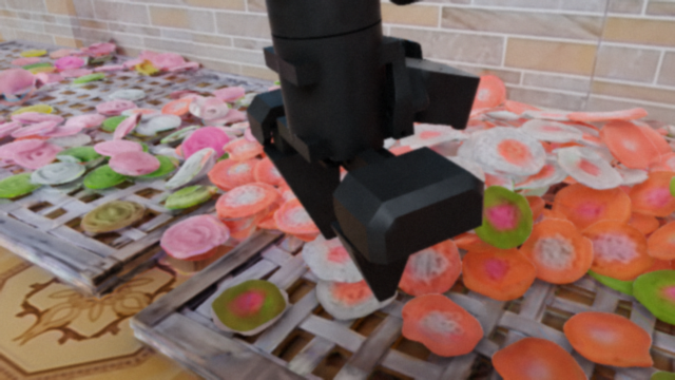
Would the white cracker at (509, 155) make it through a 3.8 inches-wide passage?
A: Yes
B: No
A

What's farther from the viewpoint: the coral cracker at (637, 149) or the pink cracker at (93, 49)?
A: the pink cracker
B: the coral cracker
A

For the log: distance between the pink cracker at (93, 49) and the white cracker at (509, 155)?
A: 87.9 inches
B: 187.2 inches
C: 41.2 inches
C

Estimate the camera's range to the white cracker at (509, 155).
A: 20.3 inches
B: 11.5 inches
A

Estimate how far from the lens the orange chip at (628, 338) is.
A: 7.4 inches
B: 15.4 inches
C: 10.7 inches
B

